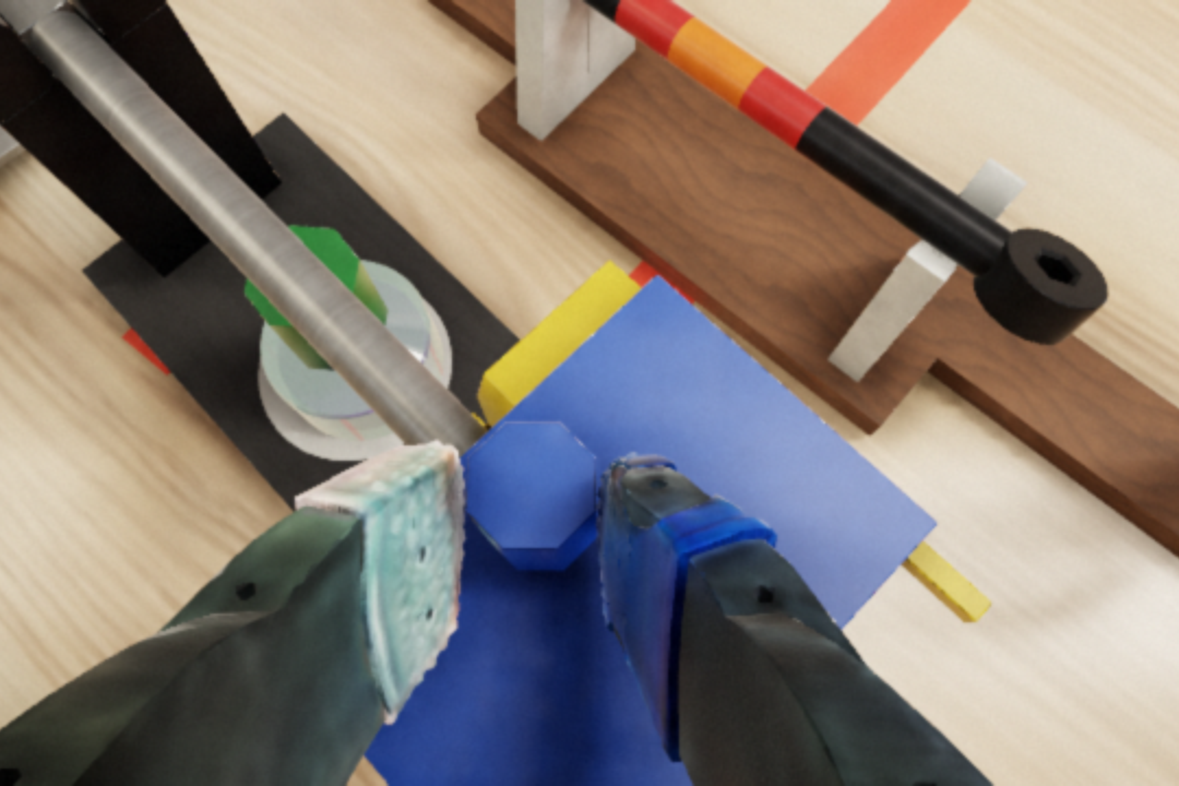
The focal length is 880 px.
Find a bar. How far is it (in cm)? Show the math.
Position in the image: (267, 234)
Endpoints: (212, 240), (256, 196)
Apparent size = sqrt((256 - 212)**2 + (240 - 196)**2) = 62 px
Real size ~ 1.2 cm
Depth = focal length * real size / apparent size = 880 * 1.2 / 62 = 17.0 cm
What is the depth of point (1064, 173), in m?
0.267
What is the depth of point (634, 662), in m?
0.104
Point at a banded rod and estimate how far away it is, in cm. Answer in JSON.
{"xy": [1046, 308], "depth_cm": 18.3}
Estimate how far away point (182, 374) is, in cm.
24.5
